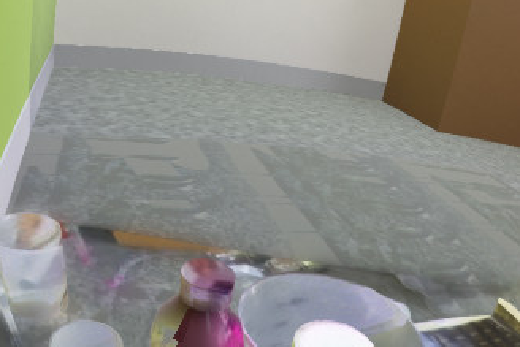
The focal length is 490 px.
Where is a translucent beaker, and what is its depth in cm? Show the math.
Location: (15, 246)
Opposite edges: (17, 213), (52, 318)
Span in pixels = √((52 - 17)² + (318 - 213)²) = 111 px
True span ≈ 11.3 cm
Depth = focal length × true span / span in pixels = 490 × 11.3 / 111 = 49.9 cm
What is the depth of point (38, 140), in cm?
92.4
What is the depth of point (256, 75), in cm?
180.7
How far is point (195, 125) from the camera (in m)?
1.155
